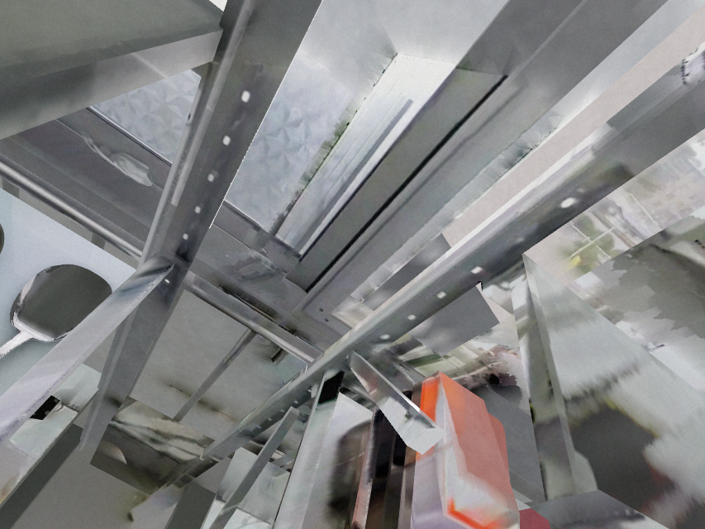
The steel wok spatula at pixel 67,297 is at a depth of 49.6cm.
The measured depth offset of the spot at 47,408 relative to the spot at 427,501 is 33.0cm.
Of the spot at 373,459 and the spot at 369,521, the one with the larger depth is the spot at 373,459.
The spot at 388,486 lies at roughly 49.7cm from the camera.
